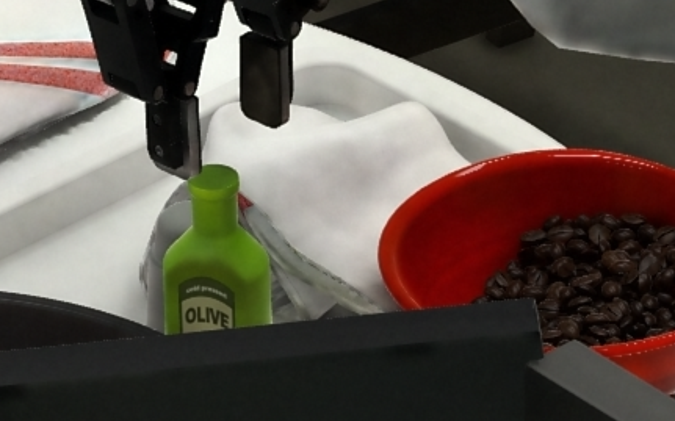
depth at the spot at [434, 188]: 231 cm.
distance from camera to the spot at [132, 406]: 133 cm.
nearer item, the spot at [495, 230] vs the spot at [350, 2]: The spot at [495, 230].
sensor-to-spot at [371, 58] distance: 247 cm.
